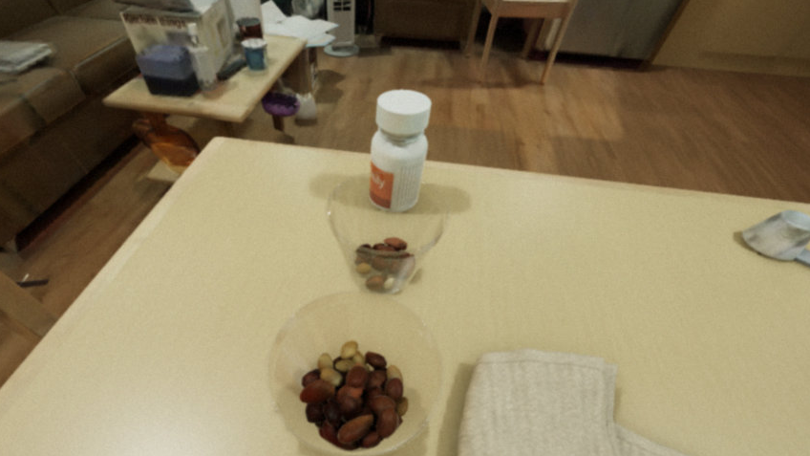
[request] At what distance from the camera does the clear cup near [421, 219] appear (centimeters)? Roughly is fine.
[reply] 28 centimetres
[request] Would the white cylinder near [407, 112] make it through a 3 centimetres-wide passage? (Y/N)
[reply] N
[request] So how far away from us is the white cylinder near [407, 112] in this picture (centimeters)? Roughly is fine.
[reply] 27 centimetres
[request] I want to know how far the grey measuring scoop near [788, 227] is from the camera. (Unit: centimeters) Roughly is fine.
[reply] 30 centimetres
